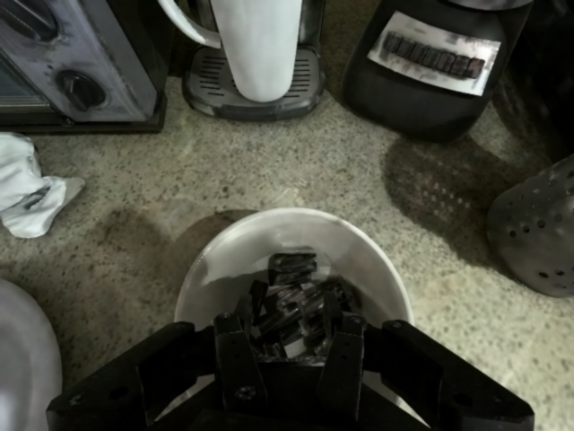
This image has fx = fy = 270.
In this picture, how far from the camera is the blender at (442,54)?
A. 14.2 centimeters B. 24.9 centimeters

B. 24.9 centimeters

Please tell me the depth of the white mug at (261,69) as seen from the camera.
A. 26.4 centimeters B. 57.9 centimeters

A. 26.4 centimeters

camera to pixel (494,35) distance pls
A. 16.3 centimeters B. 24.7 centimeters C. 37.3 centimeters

B. 24.7 centimeters

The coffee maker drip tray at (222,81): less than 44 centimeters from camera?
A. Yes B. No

A. Yes

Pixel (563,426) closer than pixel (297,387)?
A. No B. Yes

A. No

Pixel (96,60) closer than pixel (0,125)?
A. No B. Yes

B. Yes

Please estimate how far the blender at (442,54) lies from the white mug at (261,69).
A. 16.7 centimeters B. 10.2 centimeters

A. 16.7 centimeters

